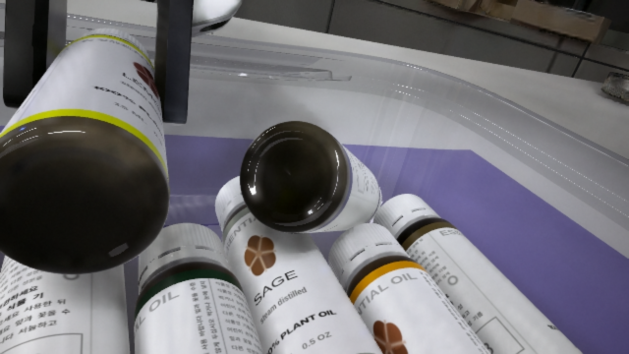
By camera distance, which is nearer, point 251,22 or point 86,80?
point 86,80

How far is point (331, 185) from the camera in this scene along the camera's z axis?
0.083 meters

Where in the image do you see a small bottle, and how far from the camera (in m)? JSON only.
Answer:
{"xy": [57, 192], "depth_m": 0.055}

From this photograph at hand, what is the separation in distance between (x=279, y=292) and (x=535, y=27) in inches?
59.63

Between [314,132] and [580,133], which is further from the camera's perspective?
[580,133]

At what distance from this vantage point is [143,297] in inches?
3.37

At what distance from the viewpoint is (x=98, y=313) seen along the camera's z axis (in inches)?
2.98

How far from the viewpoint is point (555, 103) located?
52.5cm

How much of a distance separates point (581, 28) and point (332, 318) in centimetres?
149.5

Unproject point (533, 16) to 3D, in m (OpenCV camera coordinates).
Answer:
(0.695, -0.510, 1.328)

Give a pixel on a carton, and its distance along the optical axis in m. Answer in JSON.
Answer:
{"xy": [524, 12], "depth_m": 1.341}

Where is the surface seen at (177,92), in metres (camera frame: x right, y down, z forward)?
(-0.031, -0.019, 0.095)

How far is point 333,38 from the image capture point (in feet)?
1.970

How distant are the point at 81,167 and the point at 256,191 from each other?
0.039 meters

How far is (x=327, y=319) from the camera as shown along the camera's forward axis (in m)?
0.084

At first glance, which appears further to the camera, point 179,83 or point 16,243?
point 179,83

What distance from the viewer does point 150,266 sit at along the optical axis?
93 mm

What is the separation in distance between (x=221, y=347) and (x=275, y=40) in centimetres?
46.0

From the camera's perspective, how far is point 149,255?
0.097m
